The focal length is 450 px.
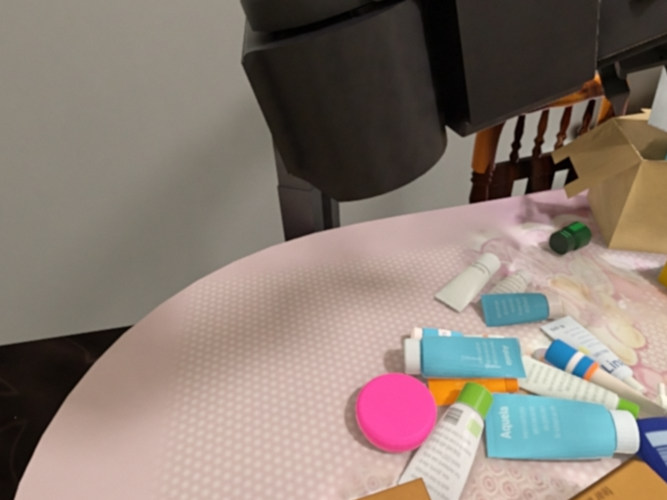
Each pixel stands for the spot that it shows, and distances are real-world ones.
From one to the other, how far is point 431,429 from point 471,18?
48.0 centimetres

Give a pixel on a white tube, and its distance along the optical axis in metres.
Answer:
(448, 478), 0.506 metres

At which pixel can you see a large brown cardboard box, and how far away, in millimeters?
(640,213), 771 millimeters

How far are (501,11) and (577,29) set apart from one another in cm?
4.6

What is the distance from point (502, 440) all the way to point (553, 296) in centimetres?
25.6

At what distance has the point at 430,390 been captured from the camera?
60.9 centimetres

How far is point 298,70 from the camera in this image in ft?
0.644

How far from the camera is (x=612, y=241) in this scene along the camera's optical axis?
817 mm

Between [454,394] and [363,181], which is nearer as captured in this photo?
[363,181]

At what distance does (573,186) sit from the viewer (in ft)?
2.633

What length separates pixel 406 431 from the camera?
53.8 centimetres

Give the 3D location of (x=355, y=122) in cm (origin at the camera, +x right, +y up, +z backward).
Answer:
(1.2, 6.1, -20.9)

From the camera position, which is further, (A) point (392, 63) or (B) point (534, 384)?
(B) point (534, 384)

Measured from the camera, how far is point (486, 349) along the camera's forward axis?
607 mm

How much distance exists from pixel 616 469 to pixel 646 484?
0.026 metres

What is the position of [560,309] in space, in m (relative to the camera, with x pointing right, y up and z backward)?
(0.354, -0.090, -0.676)

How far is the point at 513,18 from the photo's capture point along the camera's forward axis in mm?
205

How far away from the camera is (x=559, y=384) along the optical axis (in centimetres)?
58.2

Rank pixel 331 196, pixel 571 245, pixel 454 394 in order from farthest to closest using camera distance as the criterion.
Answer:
pixel 571 245 → pixel 454 394 → pixel 331 196
